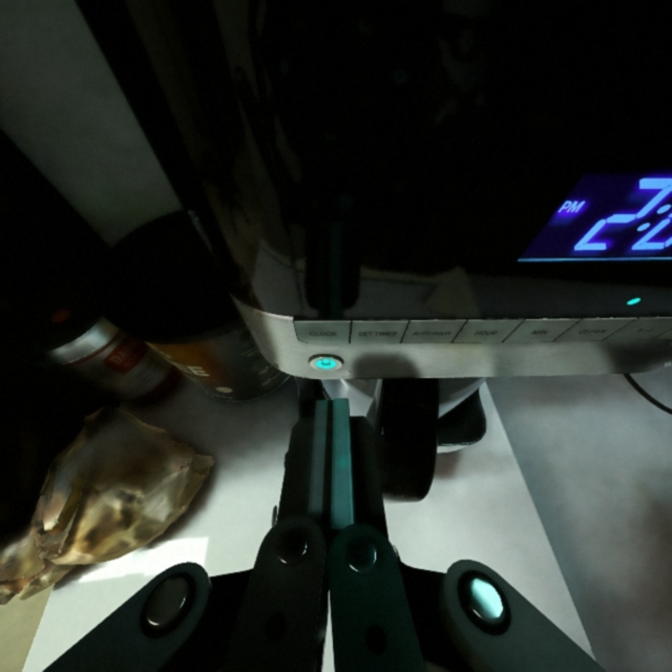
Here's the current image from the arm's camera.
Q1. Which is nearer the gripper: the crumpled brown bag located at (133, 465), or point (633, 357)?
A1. Point (633, 357)

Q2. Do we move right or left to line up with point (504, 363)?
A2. Right

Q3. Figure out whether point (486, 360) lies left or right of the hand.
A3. Right

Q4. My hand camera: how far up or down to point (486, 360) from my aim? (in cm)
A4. Up: 1.5 centimetres

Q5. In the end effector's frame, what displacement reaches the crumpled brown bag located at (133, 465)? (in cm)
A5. Left: 19.0 centimetres, down: 15.5 centimetres, forward: 9.7 centimetres

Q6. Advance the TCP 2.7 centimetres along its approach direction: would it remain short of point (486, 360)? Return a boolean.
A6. False

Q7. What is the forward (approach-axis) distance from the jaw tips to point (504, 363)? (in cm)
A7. ~1.6 centimetres

